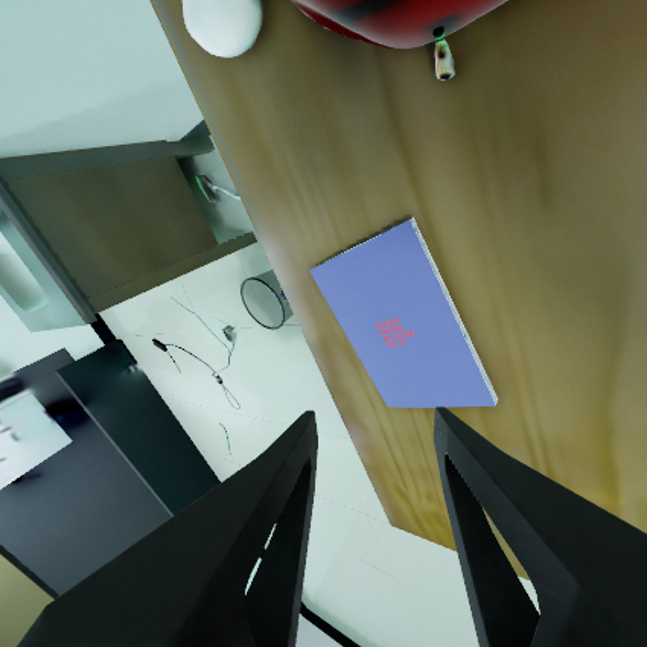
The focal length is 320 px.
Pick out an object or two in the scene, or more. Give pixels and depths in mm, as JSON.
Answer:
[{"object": "blue notebook", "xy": [417, 366], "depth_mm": 361}]

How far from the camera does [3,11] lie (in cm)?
52.7

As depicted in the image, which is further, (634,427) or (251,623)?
(634,427)

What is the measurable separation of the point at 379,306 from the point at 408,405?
14.2 centimetres

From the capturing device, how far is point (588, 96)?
185 mm

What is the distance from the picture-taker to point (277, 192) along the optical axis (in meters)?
0.369

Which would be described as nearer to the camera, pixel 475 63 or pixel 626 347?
pixel 475 63

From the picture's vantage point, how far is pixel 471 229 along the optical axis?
263 mm

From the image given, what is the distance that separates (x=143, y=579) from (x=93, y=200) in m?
1.334

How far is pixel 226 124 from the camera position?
1.194 feet

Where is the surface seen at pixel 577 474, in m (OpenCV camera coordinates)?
(0.268, 0.158, 0.318)

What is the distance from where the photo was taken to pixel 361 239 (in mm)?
334

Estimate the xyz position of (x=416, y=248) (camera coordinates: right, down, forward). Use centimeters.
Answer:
(8.8, -6.9, 29.3)

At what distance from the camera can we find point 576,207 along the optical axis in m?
0.214

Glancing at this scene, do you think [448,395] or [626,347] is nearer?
[626,347]

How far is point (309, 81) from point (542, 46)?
0.589 feet

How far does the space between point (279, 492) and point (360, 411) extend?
43.5cm

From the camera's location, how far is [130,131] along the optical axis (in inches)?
43.37
